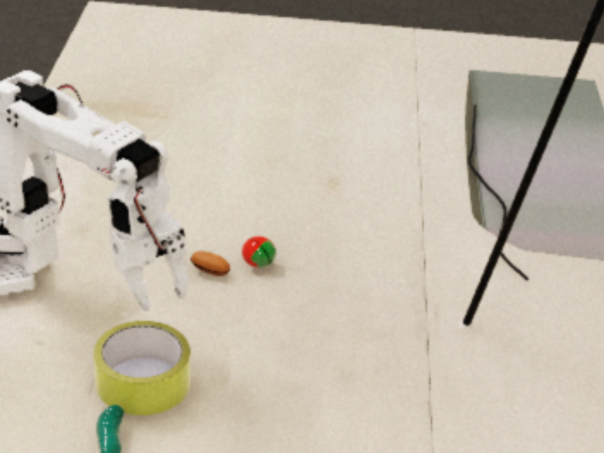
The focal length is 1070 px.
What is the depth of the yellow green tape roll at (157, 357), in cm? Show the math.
Physical span ≈ 9.6 cm
Edge pixels: (94, 368), (190, 368)
Span in the image = 190 - 94 = 96 px
Distance = focal length × physical span / span in the image = 1070 × 9.6 / 96 = 107.0 cm
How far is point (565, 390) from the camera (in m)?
1.146
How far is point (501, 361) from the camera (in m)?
1.178
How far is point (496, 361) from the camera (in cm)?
117.7
